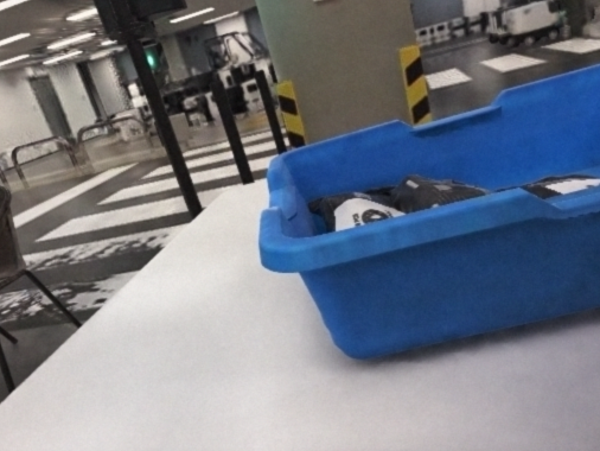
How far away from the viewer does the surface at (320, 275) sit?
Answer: 21.5 centimeters
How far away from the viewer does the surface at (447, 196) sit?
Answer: 29.3 centimeters
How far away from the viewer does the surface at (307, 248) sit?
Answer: 19.6 centimeters
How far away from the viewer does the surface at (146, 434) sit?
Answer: 23.9 centimeters
